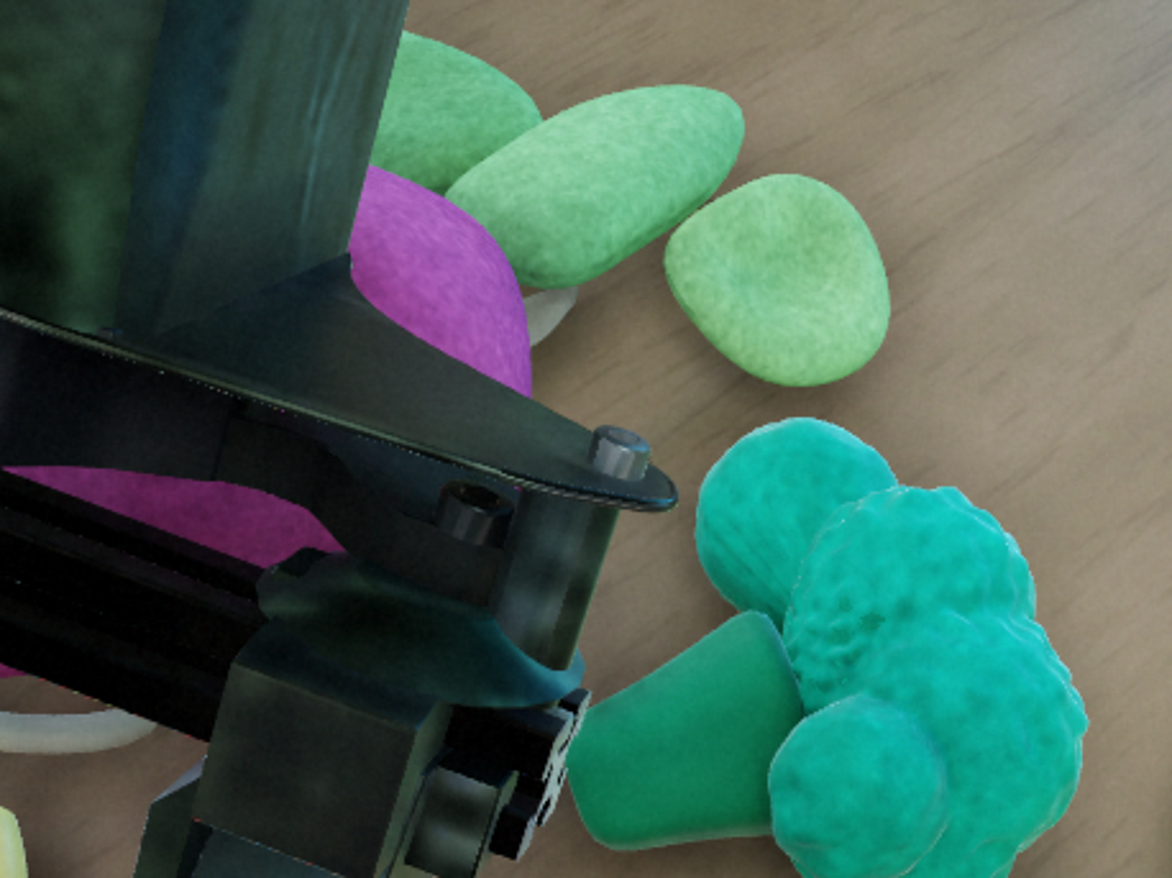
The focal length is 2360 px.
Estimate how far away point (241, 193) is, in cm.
17.2
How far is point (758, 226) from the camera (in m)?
0.279
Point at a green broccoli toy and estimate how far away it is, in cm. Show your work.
Position in the image: (894, 707)
Edge pixels: (714, 632), (1064, 811)
Size in pixels = √((1064 - 714)² + (811 - 632)²) = 393 px
True size ≈ 4.0 cm
Depth = focal length · true size / size in pixels = 2360 · 4.0 / 393 = 24.0 cm
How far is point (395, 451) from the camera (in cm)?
18.1
